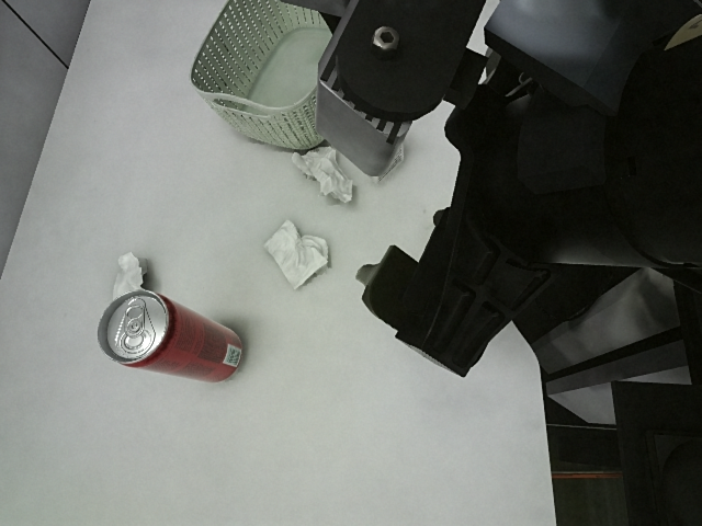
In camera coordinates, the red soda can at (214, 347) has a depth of 14.8 inches.
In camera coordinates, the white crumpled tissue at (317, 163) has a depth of 19.4 inches.
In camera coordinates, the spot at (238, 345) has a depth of 17.0 inches.
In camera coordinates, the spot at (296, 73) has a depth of 21.9 inches.
